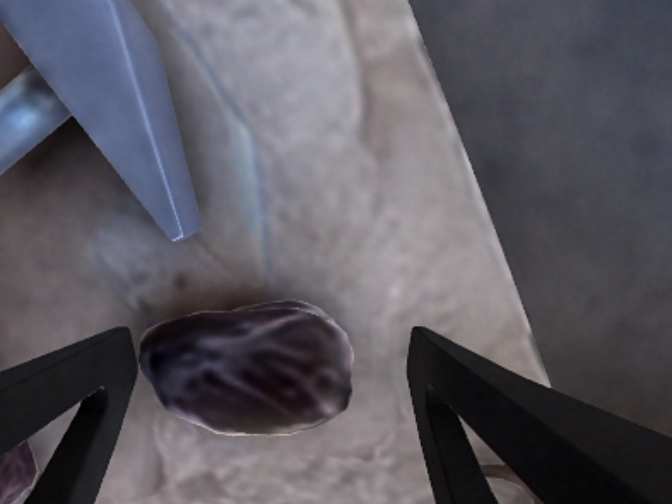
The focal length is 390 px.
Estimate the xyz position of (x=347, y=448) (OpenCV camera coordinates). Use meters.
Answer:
(0.003, 0.061, 0.121)

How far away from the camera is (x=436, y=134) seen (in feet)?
0.345

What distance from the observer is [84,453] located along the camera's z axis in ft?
0.236

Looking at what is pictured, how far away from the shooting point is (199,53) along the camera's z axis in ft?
0.314

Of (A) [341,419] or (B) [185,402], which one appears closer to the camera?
(B) [185,402]

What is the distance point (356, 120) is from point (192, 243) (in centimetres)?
5.5

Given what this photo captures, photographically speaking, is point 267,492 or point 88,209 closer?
point 88,209

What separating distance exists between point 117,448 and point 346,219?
0.098 meters

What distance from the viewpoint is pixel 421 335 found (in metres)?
0.088

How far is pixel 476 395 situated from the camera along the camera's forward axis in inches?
2.49

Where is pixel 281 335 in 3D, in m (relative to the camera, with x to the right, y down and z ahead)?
(-0.013, 0.019, 0.089)

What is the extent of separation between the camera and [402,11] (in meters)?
0.099

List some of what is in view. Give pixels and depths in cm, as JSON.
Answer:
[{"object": "metal hammer", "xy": [130, 108], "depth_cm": 7.4}]

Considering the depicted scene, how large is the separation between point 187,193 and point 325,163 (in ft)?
0.120

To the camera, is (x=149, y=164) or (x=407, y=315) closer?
(x=149, y=164)

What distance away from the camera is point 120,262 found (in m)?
0.102

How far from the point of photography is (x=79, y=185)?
0.098 metres

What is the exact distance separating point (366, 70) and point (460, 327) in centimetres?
7.5
